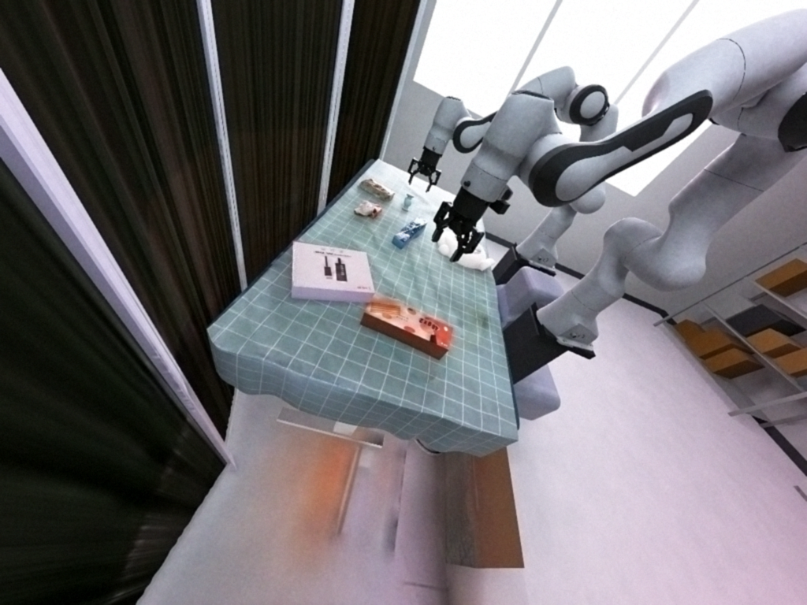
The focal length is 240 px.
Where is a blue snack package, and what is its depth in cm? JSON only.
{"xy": [420, 224], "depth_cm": 95.6}
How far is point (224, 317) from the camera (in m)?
0.464
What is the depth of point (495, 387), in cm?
60.7
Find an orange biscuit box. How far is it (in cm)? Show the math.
Location: (413, 331)
Opposite edges: (366, 307), (449, 345)
Size in pixels = √((449 - 366)² + (345 - 307)²) = 91 px
True size ≈ 21.8 cm
Depth = focal length · true size / size in pixels = 240 · 21.8 / 91 = 57.5 cm
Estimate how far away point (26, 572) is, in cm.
26.8
